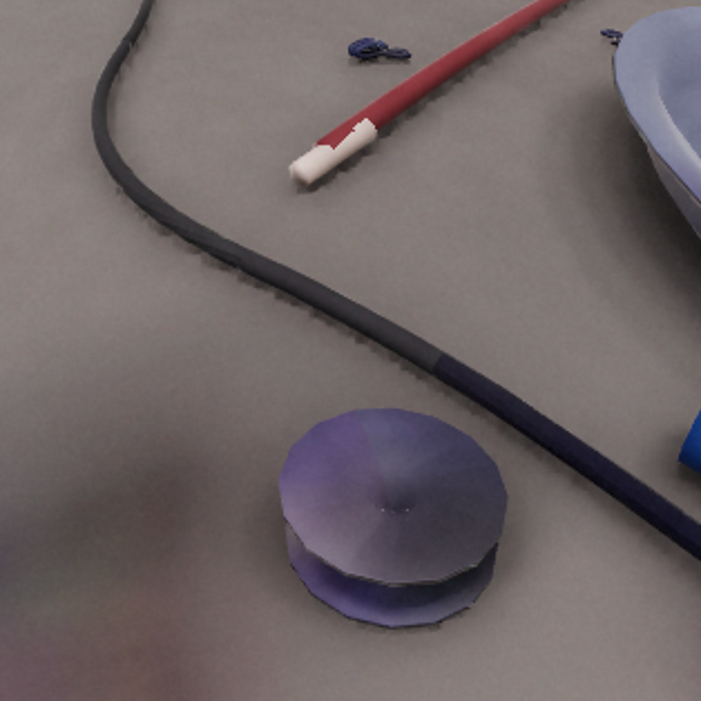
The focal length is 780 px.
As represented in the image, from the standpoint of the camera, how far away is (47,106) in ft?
0.564

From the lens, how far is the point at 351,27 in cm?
20.2

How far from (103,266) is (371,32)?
11.2 cm

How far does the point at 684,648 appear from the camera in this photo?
75mm

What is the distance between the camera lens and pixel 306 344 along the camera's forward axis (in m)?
0.110

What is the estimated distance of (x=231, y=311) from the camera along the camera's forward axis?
0.115m

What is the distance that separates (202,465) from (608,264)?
7.3cm

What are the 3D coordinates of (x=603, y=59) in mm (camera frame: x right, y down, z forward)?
(63, -82, 196)

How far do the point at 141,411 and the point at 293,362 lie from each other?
0.021m

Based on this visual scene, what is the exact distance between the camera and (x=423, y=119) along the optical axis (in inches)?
6.34

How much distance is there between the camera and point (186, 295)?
118mm

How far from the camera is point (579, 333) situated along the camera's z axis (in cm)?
11.2

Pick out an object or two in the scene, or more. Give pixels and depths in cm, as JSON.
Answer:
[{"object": "purple-grey bobbin", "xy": [407, 507], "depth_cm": 7.9}]

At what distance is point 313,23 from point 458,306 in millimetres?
125

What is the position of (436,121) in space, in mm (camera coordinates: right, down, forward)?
(16, -48, 161)
